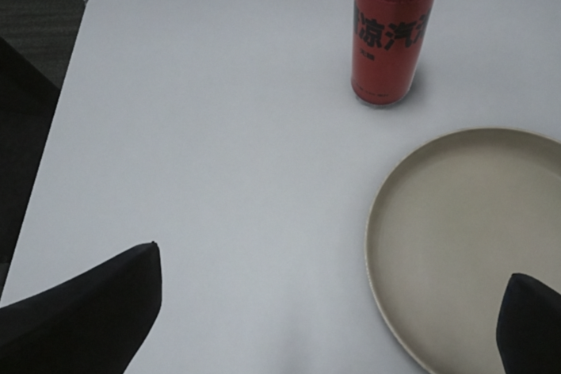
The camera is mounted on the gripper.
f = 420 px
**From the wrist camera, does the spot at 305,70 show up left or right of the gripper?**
Left

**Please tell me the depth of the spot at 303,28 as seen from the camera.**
Approx. 17.5 in

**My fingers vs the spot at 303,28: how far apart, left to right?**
1.4 in left

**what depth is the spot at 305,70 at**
Approx. 16.7 in

